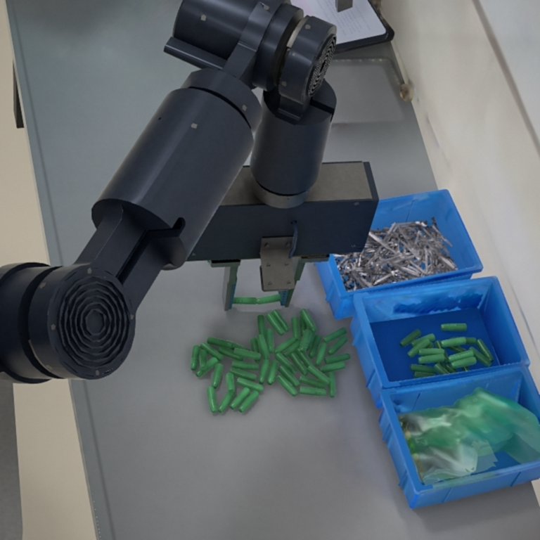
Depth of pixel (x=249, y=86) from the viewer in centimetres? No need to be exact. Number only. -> 102
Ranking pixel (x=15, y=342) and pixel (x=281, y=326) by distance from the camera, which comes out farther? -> pixel (x=281, y=326)
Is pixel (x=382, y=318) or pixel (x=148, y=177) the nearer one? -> pixel (x=148, y=177)
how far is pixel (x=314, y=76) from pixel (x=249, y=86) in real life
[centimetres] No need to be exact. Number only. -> 5
